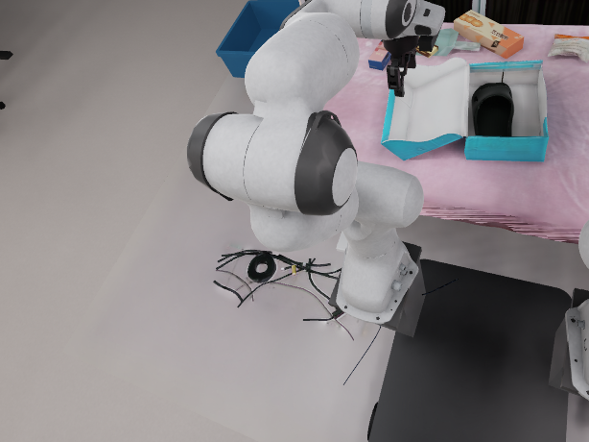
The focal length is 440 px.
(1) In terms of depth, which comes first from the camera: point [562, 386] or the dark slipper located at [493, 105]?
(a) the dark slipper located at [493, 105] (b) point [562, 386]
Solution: b
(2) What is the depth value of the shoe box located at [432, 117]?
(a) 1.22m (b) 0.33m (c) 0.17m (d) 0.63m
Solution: a
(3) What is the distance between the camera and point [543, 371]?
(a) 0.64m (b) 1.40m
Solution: b
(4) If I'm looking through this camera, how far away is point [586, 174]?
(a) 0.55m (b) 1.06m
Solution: b
